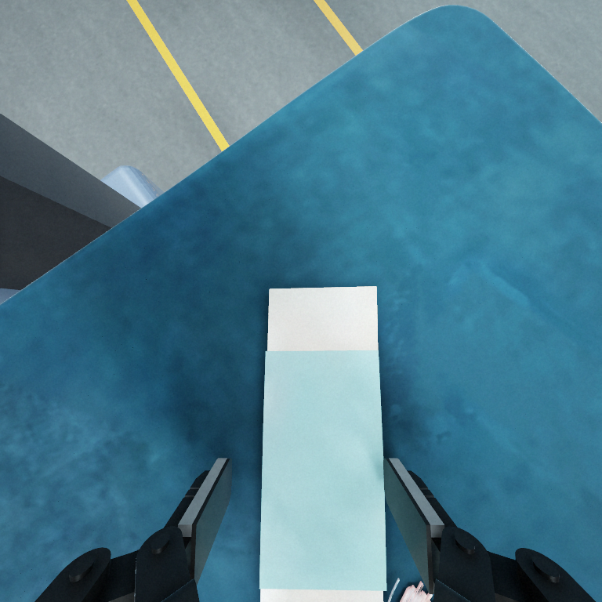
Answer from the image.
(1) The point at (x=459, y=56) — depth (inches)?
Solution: Close to 5.5 inches.
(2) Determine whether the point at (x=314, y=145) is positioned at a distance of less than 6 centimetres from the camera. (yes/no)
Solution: No.
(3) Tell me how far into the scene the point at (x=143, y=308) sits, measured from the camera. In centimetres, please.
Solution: I'd say 12.9 centimetres.
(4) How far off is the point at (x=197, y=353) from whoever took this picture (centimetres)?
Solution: Estimated at 12.5 centimetres.
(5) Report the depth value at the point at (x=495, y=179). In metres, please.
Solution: Close to 0.130 metres.
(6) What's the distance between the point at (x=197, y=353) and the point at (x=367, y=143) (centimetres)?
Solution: They're about 17.6 centimetres apart.
